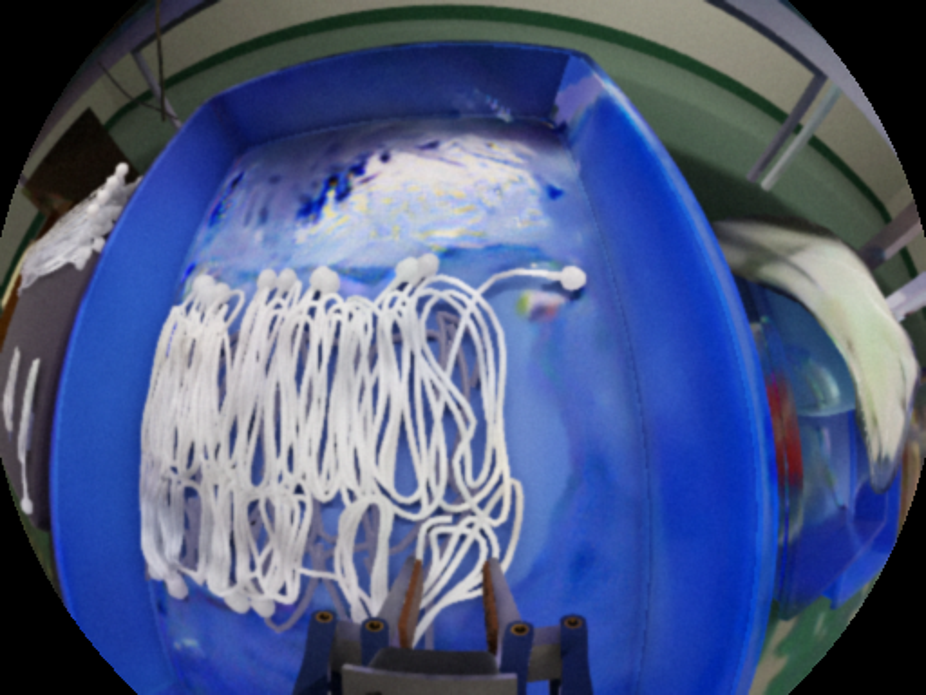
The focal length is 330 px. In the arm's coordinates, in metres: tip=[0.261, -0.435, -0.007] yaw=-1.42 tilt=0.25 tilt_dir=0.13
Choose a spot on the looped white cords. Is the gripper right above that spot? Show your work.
Looped white cords: at (284, 399)
Spot straight below the gripper: (453, 568)
Offset right in the image ≈ -0.096 m
Offset up in the image ≈ 0.091 m
Image right, in the arm's axes = (cos(yaw), sin(yaw)) = (cos(-1.42), sin(-1.42)) = (0.150, -0.989)
Image up, in the arm's axes = (-sin(yaw), cos(yaw)) = (0.989, 0.150)
Move = offset right · image right + offset up · image up = -0.096 · (0.150, -0.989) + 0.091 · (0.989, 0.150) = (0.076, 0.109) m
Goal = tip + move = (0.261, -0.435) + (0.076, 0.109) = (0.337, -0.326) m
Length of the move = √(0.076² + 0.109²) = 0.133 m
Lined up (within 0.02 m)? 0.133 ≥ 0.02, so no
